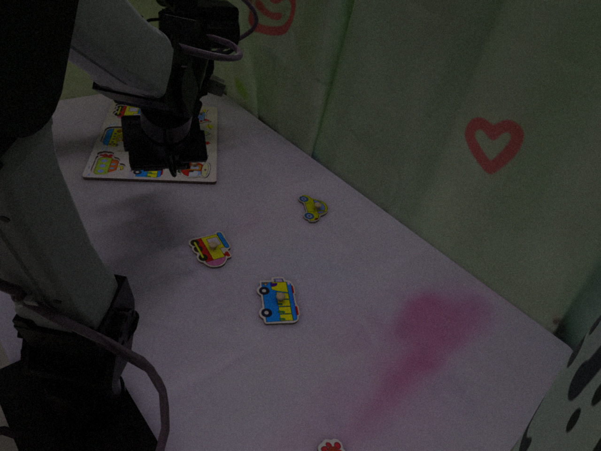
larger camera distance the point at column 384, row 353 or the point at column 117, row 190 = the point at column 117, row 190
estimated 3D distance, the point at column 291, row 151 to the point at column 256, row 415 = 0.569 meters
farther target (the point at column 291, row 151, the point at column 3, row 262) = the point at column 291, row 151
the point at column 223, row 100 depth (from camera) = 1.065 meters
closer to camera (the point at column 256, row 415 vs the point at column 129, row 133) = the point at column 256, row 415
